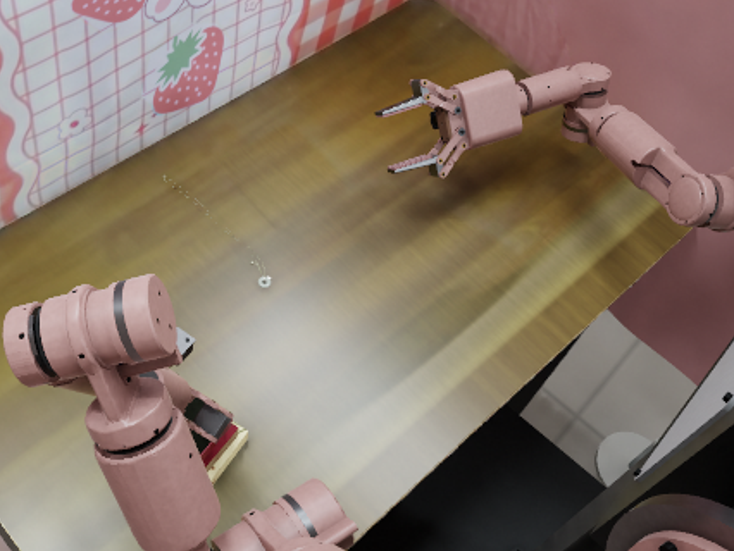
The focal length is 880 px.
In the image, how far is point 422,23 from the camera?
1480 mm

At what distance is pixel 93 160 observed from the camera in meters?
1.182

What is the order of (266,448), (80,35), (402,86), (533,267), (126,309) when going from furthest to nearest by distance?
1. (402,86)
2. (533,267)
3. (266,448)
4. (80,35)
5. (126,309)

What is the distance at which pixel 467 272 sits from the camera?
122.4 centimetres

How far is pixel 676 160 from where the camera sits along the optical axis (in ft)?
3.619

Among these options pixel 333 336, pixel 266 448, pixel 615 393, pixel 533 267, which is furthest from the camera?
pixel 615 393

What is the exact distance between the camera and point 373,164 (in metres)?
1.300

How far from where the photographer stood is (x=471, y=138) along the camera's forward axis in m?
1.153

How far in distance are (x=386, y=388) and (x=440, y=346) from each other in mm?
96

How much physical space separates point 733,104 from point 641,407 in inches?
37.53

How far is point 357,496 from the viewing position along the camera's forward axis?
1.030 m

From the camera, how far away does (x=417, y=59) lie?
143.2 centimetres

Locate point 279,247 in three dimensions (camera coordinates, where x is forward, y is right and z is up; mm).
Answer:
(1196, -118, 39)

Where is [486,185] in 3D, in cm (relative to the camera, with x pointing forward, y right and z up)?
(131.4, 17.7, 13.4)

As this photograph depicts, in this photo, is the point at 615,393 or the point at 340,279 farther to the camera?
the point at 615,393

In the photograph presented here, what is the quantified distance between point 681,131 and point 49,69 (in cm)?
88.4

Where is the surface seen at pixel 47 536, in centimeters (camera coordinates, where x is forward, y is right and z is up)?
(94.9, -34.5, -28.2)

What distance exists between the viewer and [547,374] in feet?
5.627

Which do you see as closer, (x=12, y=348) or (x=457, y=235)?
(x=12, y=348)

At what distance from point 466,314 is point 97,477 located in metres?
0.510

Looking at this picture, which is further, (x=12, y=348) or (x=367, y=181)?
(x=367, y=181)

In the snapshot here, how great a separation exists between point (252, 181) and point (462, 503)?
0.648m

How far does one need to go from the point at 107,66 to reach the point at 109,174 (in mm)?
207
